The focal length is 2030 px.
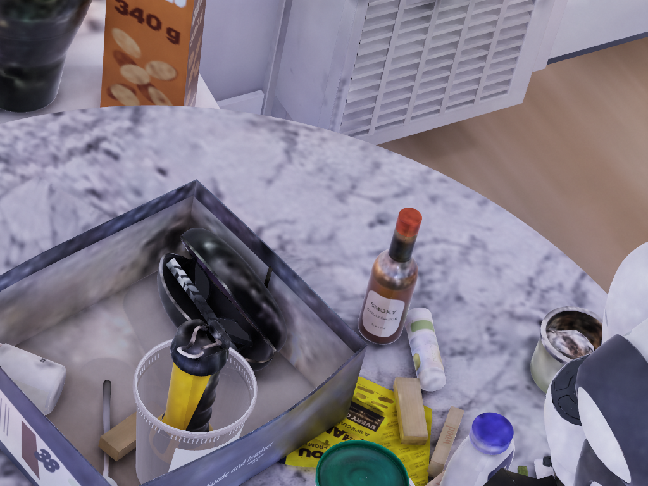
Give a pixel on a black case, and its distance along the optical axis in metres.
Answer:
(218, 254), 2.048 metres

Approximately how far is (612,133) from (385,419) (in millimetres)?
1568

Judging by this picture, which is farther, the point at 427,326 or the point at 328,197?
the point at 328,197

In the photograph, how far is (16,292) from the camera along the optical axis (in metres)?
1.994

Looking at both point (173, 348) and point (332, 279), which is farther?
point (332, 279)

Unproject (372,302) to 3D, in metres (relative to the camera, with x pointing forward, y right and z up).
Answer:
(2.095, 0.050, -0.061)

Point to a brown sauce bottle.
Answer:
[380,324]

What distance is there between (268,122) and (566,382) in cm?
77.8

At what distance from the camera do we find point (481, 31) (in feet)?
10.330

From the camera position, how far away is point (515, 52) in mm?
3238

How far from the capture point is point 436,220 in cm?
227.1

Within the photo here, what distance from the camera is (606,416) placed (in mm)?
1245

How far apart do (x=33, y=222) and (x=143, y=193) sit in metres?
0.130

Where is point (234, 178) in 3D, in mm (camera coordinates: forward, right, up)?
(2264, -100, 72)

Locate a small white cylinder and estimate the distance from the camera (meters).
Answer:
[423,319], 2.129 meters

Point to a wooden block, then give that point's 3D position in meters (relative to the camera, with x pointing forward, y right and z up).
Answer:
[407,413], at (2.059, 0.085, -0.173)

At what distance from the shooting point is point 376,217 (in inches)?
88.96

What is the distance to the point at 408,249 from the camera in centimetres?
204.1

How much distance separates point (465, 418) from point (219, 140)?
45.0 cm

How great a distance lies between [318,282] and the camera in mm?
2181

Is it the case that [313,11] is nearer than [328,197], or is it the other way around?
[328,197]
